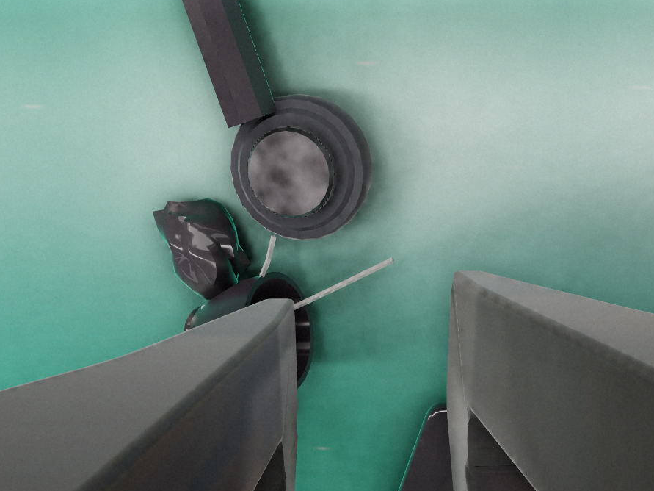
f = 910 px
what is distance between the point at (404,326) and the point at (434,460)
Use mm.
About 16 millimeters
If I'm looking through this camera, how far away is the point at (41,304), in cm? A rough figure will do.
About 11 centimeters
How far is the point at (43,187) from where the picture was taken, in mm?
About 109 millimeters
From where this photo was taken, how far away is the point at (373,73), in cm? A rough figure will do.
About 10 centimeters
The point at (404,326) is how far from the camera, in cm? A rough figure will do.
About 11 centimeters
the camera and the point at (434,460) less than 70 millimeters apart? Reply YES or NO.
NO
